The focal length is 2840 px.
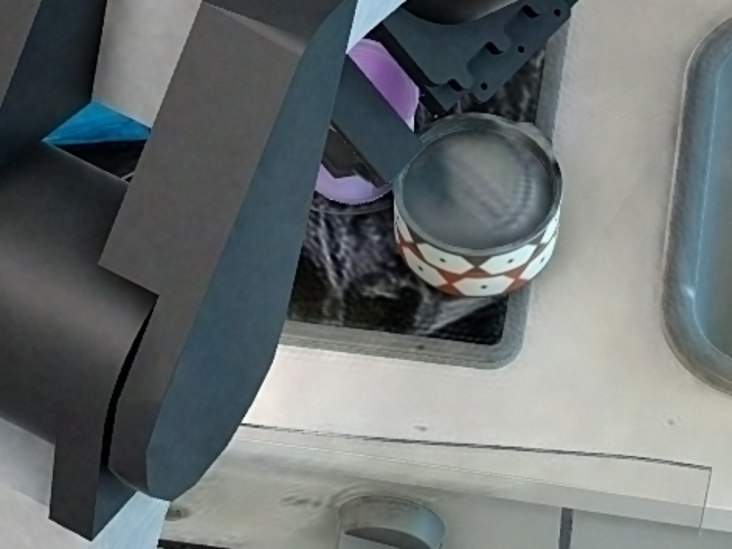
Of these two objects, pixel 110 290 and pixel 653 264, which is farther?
pixel 653 264

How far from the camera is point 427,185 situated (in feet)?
3.50

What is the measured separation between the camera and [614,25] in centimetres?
114.1

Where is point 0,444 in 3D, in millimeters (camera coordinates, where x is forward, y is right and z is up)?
(670, -86, -40)

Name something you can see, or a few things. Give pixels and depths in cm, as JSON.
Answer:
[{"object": "patterned bowl", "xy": [455, 279], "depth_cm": 106.1}, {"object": "oven knob", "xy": [368, 543], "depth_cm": 108.4}]

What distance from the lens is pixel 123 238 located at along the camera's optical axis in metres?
0.62

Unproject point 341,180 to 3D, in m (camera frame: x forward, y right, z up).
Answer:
(1.068, -0.009, 0.035)

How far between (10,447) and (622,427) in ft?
1.36

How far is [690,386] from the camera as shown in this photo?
105.3cm

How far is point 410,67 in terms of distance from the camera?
94.2 centimetres

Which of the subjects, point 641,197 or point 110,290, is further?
point 641,197

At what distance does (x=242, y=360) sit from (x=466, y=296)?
0.42 meters

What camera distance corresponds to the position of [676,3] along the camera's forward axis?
114.6cm

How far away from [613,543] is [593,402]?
0.06 m

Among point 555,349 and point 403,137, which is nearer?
point 403,137

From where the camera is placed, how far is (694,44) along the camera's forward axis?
1136mm

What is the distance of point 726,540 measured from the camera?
1063 mm

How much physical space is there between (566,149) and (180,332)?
1.685 ft
